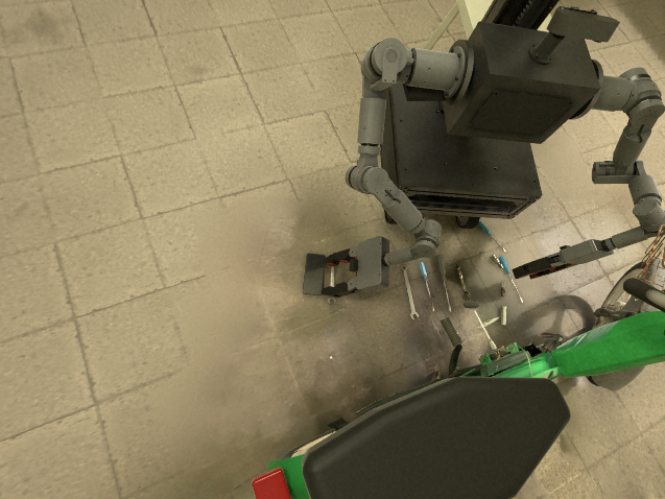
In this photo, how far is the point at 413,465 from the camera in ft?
2.19

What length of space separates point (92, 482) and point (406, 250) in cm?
118.1

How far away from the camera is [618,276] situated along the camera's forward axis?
184.1 cm

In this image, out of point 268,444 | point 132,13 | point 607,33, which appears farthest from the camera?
point 132,13

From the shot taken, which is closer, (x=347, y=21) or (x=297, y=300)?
(x=297, y=300)

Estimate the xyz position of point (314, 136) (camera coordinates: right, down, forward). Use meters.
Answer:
(-0.080, -0.507, 1.817)

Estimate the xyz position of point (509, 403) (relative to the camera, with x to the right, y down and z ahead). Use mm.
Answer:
(322, 279, 736)

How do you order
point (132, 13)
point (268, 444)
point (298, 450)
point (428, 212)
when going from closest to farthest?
point (298, 450) → point (268, 444) → point (428, 212) → point (132, 13)

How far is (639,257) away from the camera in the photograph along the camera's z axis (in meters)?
1.90

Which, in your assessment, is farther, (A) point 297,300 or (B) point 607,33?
(A) point 297,300

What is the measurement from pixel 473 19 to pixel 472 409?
1542mm

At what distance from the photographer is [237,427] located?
134.1cm

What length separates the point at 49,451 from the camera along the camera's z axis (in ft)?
4.02

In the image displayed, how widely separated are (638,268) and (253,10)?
6.718ft

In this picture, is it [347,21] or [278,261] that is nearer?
[278,261]

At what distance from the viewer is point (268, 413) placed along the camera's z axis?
1373 mm

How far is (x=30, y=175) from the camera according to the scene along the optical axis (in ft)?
4.99

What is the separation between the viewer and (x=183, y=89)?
178.1cm

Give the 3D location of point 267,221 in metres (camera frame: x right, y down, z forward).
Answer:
(-0.260, -0.111, 1.626)

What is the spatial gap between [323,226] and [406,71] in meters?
0.75

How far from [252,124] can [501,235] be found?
3.959 ft

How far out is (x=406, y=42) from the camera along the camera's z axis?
7.021 feet

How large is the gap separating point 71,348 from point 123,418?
11.46 inches
